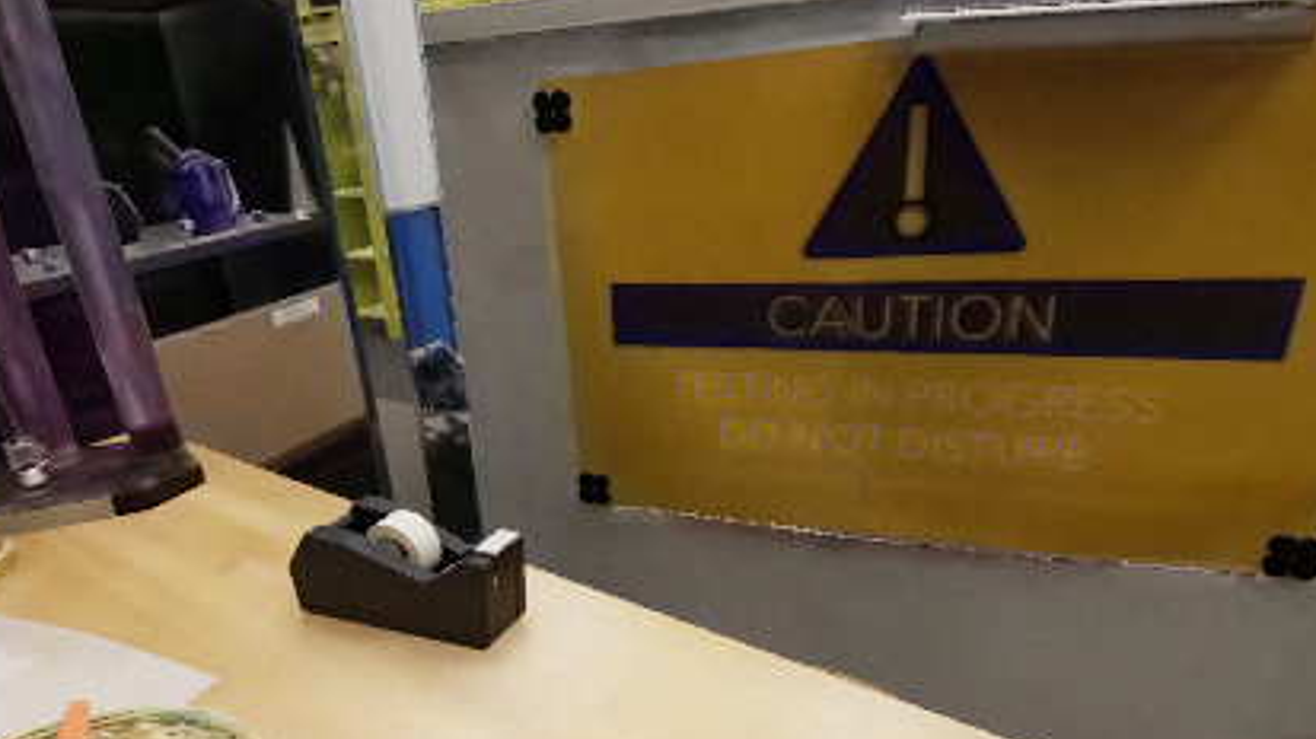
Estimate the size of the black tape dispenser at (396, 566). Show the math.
Actual size ≈ 14.0 cm
Edge pixels: (296, 545), (525, 595)
Size in pixels = √((525 - 296)² + (595 - 545)²) = 234 px
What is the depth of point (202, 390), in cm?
144.3
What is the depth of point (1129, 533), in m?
1.00
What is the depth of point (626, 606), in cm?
50.5
